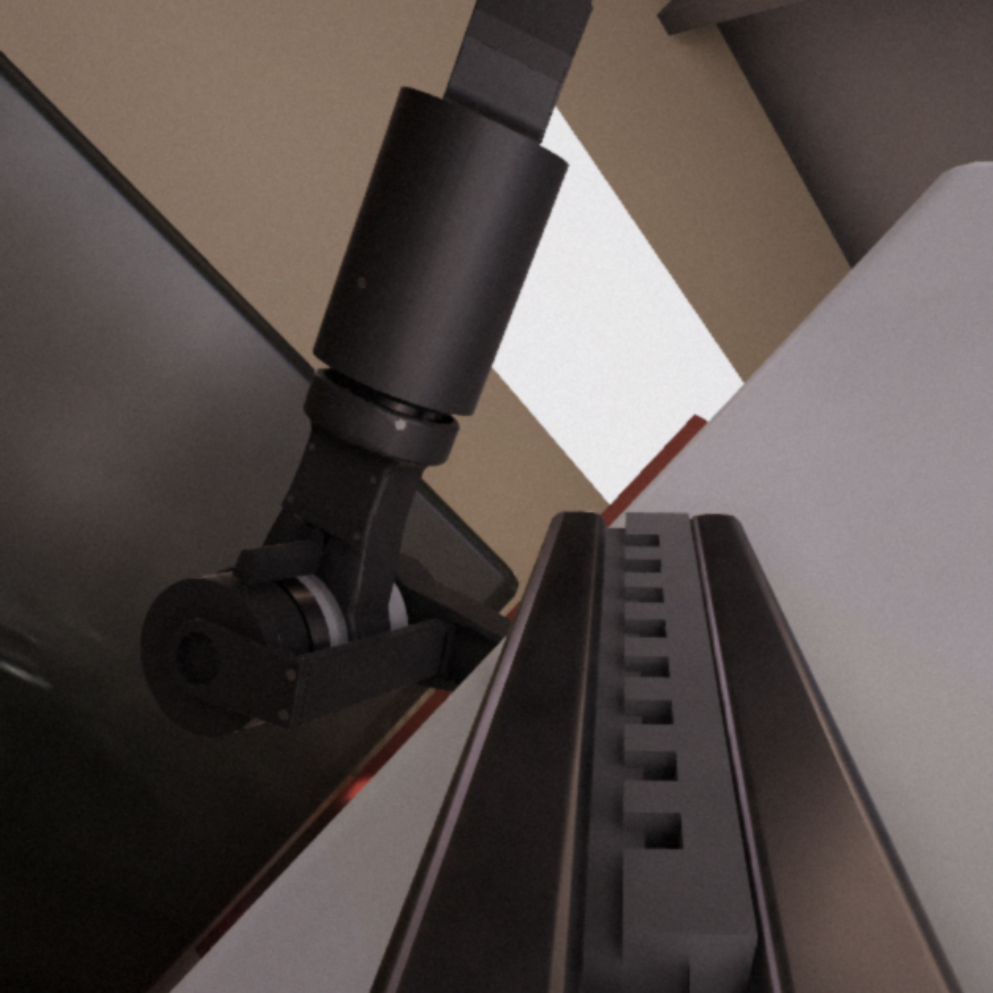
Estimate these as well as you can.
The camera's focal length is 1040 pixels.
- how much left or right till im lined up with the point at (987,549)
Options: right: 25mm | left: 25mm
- right: 25mm
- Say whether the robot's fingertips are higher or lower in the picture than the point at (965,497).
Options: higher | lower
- lower
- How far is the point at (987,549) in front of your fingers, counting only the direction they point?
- 8mm
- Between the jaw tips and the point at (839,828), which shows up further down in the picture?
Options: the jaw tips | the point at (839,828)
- the point at (839,828)
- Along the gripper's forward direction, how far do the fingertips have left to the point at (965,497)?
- 14mm
